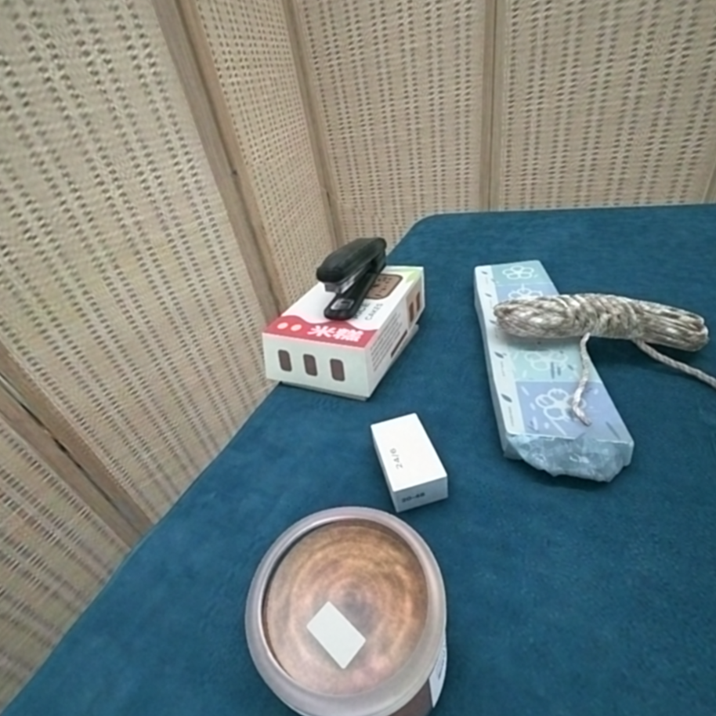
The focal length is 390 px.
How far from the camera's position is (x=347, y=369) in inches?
14.04

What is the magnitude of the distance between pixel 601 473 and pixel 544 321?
13.0cm

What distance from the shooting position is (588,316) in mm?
339

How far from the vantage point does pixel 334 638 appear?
0.522ft

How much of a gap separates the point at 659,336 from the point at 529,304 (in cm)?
10.8

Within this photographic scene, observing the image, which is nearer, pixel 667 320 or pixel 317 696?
pixel 317 696

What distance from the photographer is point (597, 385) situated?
0.305 m

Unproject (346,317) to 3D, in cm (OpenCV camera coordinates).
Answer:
(-1.1, -3.8, 37.4)

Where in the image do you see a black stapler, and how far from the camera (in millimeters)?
(352, 278), 388 millimeters

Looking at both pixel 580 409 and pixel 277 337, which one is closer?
pixel 580 409

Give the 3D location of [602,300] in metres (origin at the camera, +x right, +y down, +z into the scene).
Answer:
(0.208, -0.049, 0.344)

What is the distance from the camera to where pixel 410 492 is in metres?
0.261

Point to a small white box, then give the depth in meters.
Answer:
[420,468], 0.268 meters

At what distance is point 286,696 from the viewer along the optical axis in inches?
5.71

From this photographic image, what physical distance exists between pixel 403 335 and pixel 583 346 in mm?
165

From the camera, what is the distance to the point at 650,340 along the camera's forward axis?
0.343 meters

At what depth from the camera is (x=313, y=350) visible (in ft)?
1.196

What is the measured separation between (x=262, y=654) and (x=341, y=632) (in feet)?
0.109

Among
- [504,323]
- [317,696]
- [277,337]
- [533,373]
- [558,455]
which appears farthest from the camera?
[277,337]
